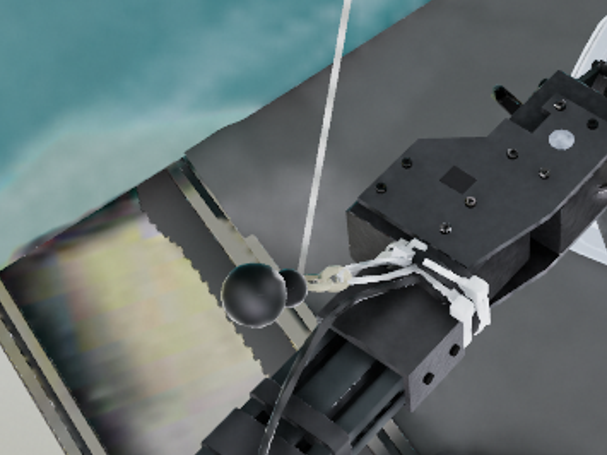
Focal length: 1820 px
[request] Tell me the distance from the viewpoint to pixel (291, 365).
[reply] Pixel (291, 365) lies at roughly 68.1 centimeters from the camera.
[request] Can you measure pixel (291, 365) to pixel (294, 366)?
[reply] From pixel (291, 365) to pixel (294, 366) it is 1.6 centimeters.
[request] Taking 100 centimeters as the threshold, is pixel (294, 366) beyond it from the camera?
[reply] Nope.
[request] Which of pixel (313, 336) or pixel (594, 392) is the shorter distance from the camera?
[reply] In this photo, of pixel (313, 336) and pixel (594, 392), the one closer to the camera is pixel (313, 336).
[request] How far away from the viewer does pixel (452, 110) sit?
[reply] In this image, the depth of pixel (452, 110) is roughly 117.9 centimeters.
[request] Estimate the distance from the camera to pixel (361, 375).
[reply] The distance from the camera to pixel (361, 375) comes out to 67.6 centimeters.
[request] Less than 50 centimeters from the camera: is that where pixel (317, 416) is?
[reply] Nope.
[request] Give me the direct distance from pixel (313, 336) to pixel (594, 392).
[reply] The straight-line distance between pixel (313, 336) and pixel (594, 392) is 43.7 centimeters.
